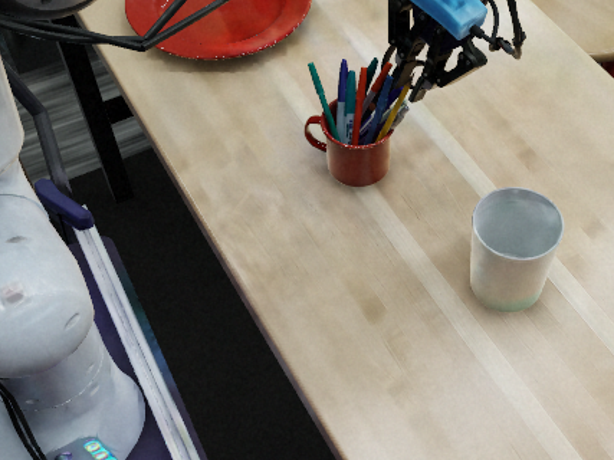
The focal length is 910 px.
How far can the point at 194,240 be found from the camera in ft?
7.679

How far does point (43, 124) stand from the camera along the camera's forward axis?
4.277 feet

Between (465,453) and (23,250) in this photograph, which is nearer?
(23,250)

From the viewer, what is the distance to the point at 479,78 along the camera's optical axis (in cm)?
124.2

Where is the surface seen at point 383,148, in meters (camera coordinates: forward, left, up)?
(1.096, -0.093, 0.098)

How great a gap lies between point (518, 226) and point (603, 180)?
0.180m

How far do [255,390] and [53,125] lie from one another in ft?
3.289

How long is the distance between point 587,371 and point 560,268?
0.136m

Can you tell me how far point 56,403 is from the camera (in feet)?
3.046

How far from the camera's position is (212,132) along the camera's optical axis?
1208 millimetres

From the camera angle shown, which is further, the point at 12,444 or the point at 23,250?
the point at 12,444

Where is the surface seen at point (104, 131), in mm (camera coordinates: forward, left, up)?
(2225, 467, 234)

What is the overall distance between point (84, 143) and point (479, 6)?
1.878m

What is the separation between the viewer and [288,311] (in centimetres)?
103.9

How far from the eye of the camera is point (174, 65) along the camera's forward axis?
128.8 cm

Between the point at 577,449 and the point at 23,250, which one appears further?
the point at 577,449

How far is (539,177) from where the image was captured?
1131 mm
